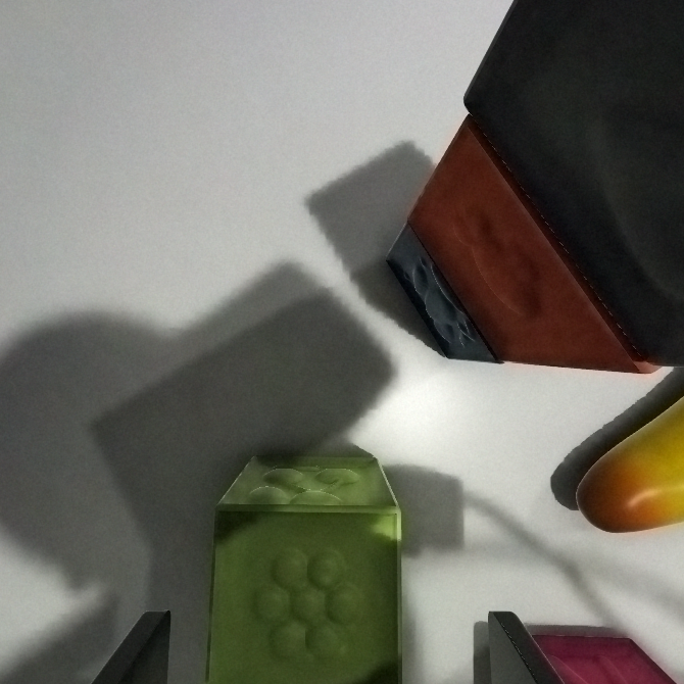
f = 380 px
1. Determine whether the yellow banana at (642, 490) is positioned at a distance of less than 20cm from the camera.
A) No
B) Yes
B
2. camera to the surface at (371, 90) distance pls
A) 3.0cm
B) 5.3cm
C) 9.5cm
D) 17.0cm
D
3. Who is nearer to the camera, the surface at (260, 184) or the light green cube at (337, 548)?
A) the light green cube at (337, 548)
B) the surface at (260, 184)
A
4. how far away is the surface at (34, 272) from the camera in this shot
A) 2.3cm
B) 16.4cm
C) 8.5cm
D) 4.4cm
B
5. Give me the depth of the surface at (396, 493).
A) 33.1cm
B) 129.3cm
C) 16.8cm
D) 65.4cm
C
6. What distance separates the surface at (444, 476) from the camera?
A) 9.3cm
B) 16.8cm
B
